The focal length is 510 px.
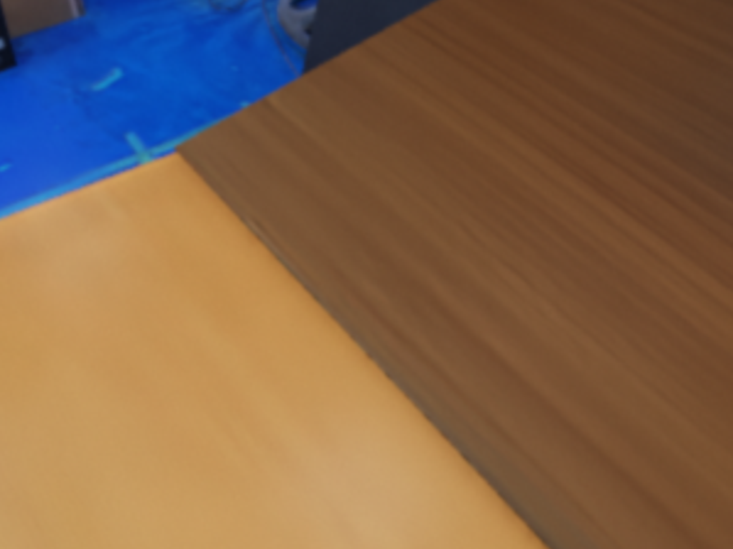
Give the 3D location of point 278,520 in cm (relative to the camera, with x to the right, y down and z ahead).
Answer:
(-2.3, 6.1, 12.1)

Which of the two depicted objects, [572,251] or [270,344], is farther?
[572,251]

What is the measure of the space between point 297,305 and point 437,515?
0.071 meters

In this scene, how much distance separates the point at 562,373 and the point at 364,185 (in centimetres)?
8.7

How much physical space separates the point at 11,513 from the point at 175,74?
53.88 inches

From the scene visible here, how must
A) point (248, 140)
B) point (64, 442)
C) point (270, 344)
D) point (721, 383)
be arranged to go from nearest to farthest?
point (64, 442) → point (270, 344) → point (721, 383) → point (248, 140)

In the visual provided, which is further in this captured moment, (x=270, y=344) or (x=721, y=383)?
(x=721, y=383)

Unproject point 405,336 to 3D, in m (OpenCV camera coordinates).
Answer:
(0.008, 0.020, 0.166)

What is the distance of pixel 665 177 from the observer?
0.712ft

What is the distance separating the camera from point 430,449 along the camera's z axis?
0.149 m

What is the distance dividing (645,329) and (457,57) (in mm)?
130

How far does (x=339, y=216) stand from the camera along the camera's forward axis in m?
0.186

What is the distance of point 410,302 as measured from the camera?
17.2cm

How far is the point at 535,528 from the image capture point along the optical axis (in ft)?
0.470

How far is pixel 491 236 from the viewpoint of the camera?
192mm

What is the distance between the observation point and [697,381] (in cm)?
17.5

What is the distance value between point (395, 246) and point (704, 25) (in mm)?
173

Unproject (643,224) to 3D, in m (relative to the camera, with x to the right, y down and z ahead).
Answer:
(0.083, -0.015, 0.204)

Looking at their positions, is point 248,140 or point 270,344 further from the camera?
point 248,140

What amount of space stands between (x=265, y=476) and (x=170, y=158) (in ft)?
0.418

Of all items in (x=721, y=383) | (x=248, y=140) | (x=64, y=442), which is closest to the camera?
(x=64, y=442)

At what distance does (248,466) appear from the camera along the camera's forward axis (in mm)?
127

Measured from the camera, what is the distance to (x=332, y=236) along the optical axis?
0.595ft
